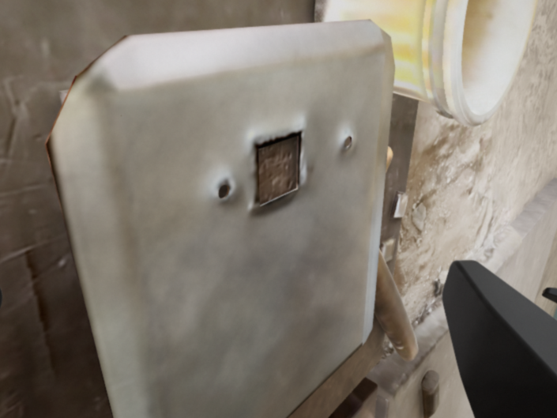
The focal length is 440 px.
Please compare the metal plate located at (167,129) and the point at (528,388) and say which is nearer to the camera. The point at (528,388).
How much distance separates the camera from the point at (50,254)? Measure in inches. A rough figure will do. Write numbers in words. Seven inches.
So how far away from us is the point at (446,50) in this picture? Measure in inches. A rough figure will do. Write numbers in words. Seven inches.
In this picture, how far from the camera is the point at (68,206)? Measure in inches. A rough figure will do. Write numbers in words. Four inches.
